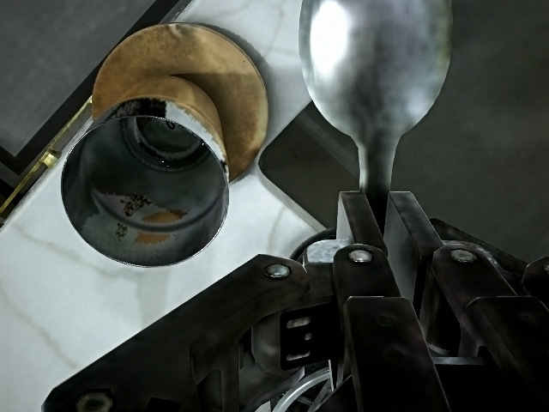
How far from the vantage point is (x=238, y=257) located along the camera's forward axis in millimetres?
378

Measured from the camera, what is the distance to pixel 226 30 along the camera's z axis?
318 millimetres

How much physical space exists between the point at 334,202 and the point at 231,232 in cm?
12.5

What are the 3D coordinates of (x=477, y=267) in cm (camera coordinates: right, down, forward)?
(4.2, 1.3, 12.3)

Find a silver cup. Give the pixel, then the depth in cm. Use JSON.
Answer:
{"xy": [135, 216], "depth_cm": 28.7}

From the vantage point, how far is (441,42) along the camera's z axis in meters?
0.15

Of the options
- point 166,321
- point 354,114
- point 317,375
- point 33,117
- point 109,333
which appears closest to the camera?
point 166,321

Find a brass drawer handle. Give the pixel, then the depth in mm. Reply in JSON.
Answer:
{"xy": [48, 159], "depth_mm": 735}

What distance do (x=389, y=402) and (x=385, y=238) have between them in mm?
93

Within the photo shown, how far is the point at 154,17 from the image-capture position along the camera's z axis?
1189mm

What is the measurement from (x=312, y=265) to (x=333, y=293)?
0.01 metres

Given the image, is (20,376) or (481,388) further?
(20,376)

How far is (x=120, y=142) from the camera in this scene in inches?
12.65

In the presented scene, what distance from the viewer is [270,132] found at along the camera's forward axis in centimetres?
34.4

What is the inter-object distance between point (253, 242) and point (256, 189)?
37mm

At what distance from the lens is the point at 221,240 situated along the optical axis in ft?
1.22

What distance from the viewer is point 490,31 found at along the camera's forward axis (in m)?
0.56

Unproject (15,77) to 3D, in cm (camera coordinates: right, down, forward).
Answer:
(-53.8, -26.7, 122.5)

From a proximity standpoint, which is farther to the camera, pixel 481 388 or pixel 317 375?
pixel 317 375
